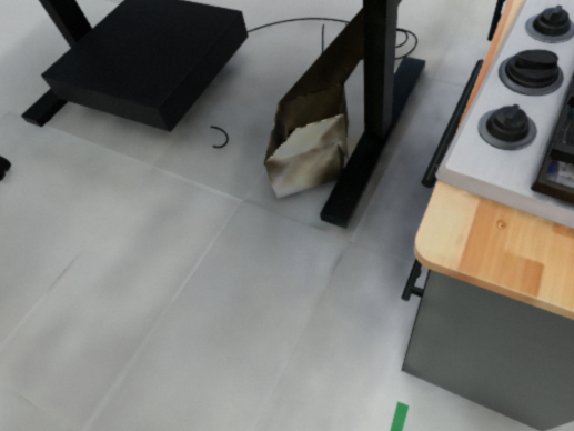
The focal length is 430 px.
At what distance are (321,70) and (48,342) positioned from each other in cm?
87.6

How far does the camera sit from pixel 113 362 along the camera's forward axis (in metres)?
0.95

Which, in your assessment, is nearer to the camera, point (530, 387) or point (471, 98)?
point (471, 98)

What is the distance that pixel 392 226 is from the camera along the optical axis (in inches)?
39.75

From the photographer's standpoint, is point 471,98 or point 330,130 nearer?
point 471,98

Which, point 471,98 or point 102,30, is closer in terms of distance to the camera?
point 471,98

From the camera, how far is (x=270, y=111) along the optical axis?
1.28m

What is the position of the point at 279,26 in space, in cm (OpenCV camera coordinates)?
(-1.8, -65.8, 150.3)

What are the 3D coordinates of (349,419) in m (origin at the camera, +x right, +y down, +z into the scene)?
(0.121, 0.382, 0.806)

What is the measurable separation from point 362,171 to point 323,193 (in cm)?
11.3

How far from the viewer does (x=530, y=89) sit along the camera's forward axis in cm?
39.2

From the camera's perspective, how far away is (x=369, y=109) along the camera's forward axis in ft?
3.37

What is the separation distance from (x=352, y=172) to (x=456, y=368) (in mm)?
536

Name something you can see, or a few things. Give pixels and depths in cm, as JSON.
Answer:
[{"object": "stove knob", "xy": [503, 119], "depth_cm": 36.2}]

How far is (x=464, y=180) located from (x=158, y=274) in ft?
2.74

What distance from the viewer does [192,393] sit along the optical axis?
882mm

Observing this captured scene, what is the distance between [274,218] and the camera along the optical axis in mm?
1076

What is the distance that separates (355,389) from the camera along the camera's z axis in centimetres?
83.2
